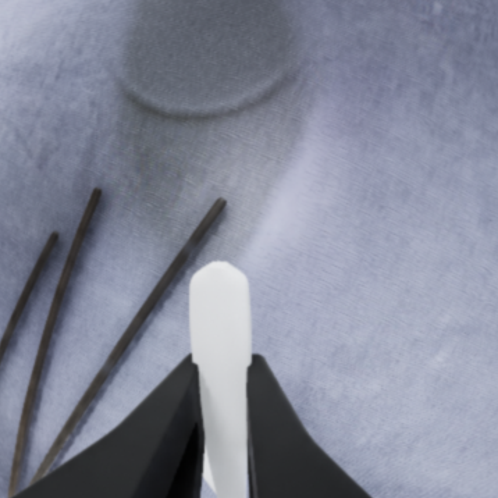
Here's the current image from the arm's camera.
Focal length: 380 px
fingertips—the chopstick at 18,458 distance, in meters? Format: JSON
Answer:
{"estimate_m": 0.213}
